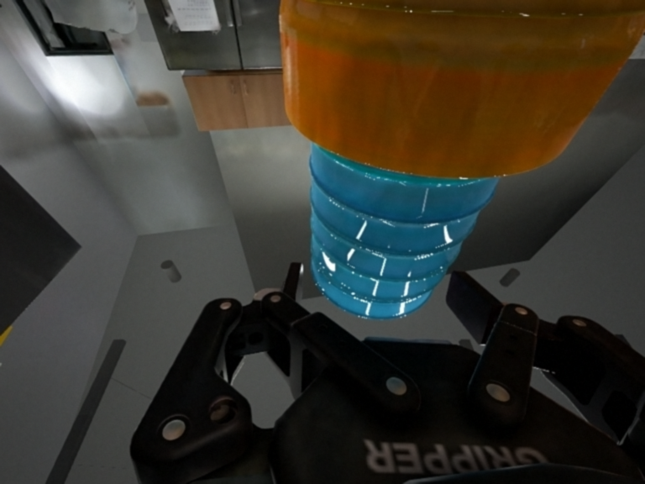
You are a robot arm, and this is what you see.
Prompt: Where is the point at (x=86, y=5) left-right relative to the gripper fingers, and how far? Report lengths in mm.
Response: left by 309 mm

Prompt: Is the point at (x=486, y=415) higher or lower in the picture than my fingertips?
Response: lower

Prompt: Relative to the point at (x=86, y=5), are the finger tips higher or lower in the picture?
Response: lower

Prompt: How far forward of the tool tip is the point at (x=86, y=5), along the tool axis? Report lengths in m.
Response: about 0.228 m

